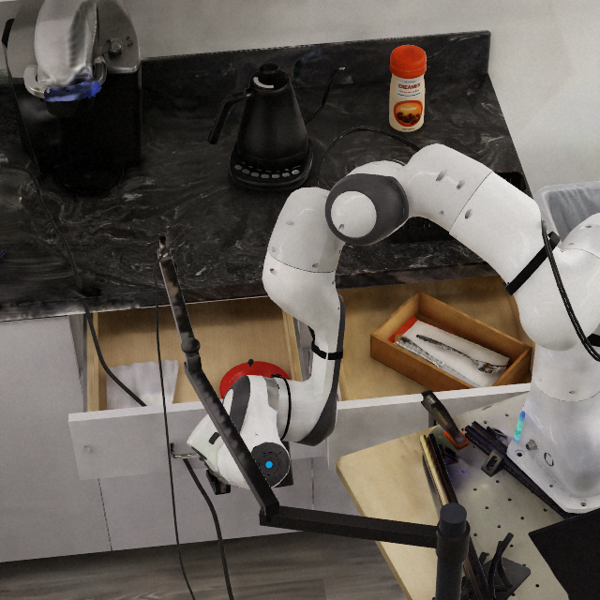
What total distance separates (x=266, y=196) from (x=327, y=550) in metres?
0.90

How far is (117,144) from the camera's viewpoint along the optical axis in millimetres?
2858

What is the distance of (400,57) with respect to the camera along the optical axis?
2888mm

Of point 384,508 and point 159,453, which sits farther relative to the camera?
point 159,453

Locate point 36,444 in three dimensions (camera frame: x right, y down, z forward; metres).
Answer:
(-0.533, 0.292, 2.920)

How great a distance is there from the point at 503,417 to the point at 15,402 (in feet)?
3.28

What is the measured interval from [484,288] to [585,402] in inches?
28.53

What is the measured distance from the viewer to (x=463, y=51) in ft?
10.18

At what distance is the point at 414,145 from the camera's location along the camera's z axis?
2315mm

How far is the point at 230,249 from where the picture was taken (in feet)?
8.99

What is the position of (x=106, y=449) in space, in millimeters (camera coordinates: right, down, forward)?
(-342, 264, 2558)

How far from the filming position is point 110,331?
9.192 ft

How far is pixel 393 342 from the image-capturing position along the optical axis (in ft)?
9.02

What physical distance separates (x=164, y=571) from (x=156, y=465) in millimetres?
725

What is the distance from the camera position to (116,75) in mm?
2728

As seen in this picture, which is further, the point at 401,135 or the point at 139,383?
the point at 401,135

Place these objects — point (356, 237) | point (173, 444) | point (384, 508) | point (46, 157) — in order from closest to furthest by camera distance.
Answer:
point (356, 237)
point (384, 508)
point (173, 444)
point (46, 157)
